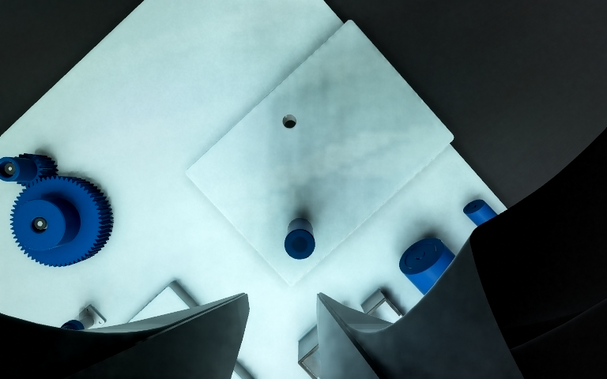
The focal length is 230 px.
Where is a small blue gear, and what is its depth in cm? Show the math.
Location: (34, 165)
Edges: (29, 154), (29, 186)
Apparent size = 186 - 154 = 32 px
Real size ≈ 2.2 cm
Distance from the camera = focal length * real size / apparent size = 230 * 2.2 / 32 = 15.8 cm
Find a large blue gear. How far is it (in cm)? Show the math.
Location: (69, 205)
Edges: (61, 176), (61, 266)
Apparent size = 266 - 176 = 90 px
Real size ≈ 6.2 cm
Distance from the camera = focal length * real size / apparent size = 230 * 6.2 / 90 = 15.8 cm
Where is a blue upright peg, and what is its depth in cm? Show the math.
Location: (297, 243)
Edges: (285, 238), (314, 238)
Apparent size = 314 - 285 = 29 px
Real size ≈ 1.5 cm
Distance from the camera = focal length * real size / apparent size = 230 * 1.5 / 29 = 11.9 cm
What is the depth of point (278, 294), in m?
0.17
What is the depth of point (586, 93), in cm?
17.2
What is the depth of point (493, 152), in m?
0.17
